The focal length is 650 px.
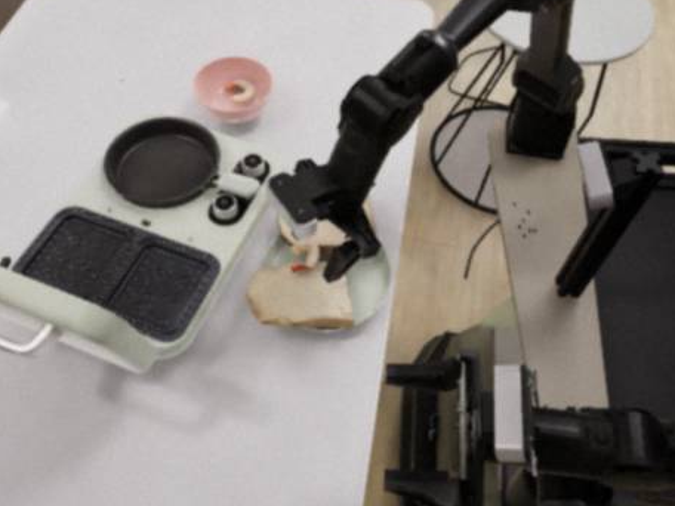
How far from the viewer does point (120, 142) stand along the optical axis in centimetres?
95.1

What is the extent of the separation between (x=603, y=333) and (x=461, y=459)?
43.5 centimetres

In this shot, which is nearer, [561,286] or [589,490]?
[589,490]

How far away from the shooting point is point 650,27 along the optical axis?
4.995 ft

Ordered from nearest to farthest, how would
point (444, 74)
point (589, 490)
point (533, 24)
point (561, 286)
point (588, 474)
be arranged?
point (588, 474) → point (589, 490) → point (444, 74) → point (533, 24) → point (561, 286)

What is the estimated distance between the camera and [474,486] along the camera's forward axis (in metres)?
0.562

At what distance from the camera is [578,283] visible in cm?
89.4

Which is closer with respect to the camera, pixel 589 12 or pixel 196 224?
pixel 196 224

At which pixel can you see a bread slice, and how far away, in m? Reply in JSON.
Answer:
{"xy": [324, 305], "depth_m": 0.849}

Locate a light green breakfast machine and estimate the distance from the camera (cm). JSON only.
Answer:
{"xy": [113, 256], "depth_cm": 86.5}

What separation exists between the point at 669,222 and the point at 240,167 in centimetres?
68.9

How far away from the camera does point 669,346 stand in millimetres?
913

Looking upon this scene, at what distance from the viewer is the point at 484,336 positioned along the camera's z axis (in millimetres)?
1349

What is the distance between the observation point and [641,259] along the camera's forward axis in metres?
0.993

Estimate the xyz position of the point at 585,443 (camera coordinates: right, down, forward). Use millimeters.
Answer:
(215, 164, 567)

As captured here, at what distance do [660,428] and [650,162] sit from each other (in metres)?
0.287

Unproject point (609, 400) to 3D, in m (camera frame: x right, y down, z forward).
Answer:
(0.362, 0.195, 0.867)

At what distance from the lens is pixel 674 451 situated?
561 mm

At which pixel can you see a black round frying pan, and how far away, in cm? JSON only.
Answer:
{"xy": [157, 154], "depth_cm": 97.1}

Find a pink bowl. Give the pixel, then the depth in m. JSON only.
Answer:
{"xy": [206, 90], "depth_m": 1.083}

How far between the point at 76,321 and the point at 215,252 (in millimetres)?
277
